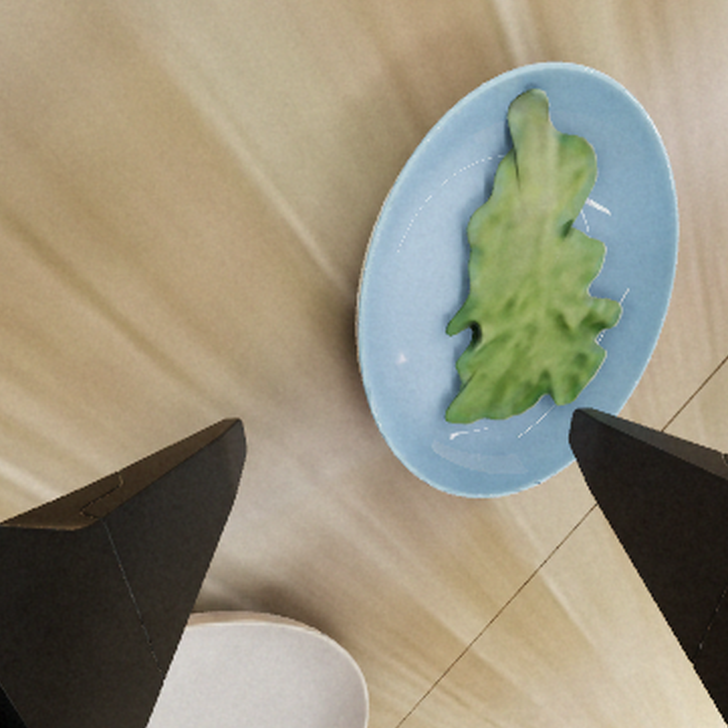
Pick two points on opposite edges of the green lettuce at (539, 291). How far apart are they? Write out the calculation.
True span ≈ 14.1 cm
Edges: (515, 415), (571, 135)
Apparent span = √((571 − 515)² + (415 − 135)²) = 286 px
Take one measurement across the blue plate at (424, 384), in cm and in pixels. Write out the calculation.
True span ≈ 19.3 cm
Edges: (446, 491), (588, 66)
Apparent span = √((588 − 446)² + (491 − 66)²) = 448 px
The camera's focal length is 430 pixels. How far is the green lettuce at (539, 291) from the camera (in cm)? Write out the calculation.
Distance = focal length × true span / apparent span = 430 × 14.1 / 286 = 21.2 cm
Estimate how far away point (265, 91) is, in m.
0.15
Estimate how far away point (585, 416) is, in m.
0.10
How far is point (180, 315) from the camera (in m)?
0.16
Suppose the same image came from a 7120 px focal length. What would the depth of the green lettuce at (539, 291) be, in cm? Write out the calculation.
Distance = focal length × true span / apparent span = 7120 × 14.1 / 286 = 351.0 cm
